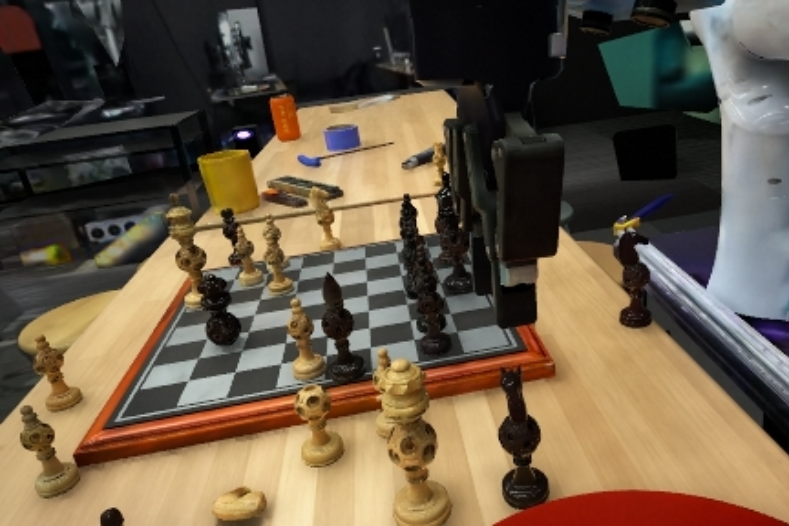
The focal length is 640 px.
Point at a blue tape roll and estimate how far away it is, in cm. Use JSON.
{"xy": [344, 136], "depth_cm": 157.6}
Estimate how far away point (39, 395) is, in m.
0.595
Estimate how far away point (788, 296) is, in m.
0.712
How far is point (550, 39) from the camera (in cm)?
29.2
